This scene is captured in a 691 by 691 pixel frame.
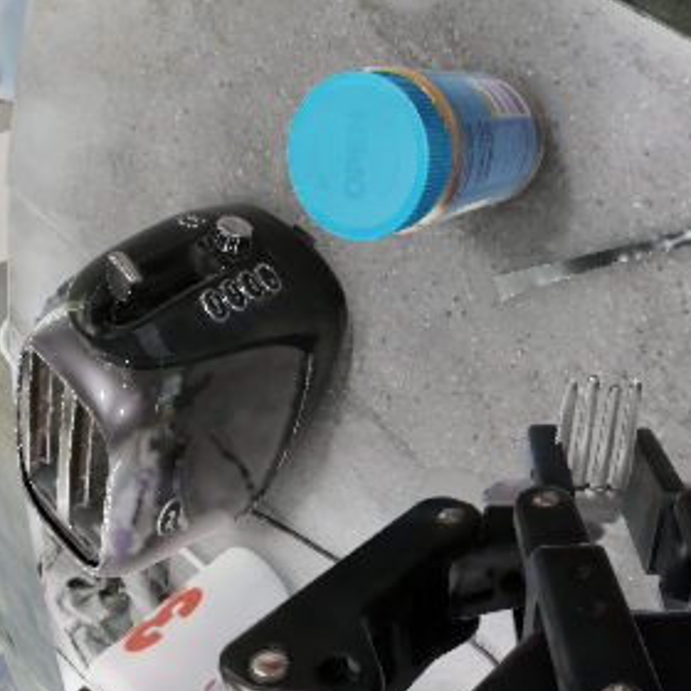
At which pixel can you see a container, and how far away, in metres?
[361, 139], 0.268 metres

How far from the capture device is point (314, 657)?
0.273 feet

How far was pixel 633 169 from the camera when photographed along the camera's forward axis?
317mm

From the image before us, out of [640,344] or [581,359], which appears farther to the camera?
[581,359]

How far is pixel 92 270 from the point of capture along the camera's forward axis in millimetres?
385

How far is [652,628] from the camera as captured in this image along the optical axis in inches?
3.33

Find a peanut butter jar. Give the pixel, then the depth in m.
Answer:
(475,124), 0.275 m

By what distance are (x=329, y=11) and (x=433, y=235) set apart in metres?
0.163

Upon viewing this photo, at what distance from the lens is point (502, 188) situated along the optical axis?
0.323 meters

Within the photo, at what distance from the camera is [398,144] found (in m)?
0.257

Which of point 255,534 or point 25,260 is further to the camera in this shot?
point 25,260

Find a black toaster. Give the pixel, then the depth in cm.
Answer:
(186,420), 37.6 cm

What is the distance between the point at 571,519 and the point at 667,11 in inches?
49.79

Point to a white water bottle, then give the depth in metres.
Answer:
(196, 618), 0.558 metres

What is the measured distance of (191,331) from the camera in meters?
0.373

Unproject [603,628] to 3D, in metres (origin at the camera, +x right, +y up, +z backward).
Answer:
(0.033, -0.037, -0.077)

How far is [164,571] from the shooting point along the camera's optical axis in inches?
31.45

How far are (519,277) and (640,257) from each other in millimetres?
72

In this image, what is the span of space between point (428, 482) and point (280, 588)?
0.779 ft

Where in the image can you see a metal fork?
(595, 499)

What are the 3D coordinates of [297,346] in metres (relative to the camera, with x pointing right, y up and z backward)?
(-0.031, 0.000, -0.429)

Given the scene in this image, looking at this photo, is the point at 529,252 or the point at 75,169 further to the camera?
the point at 75,169
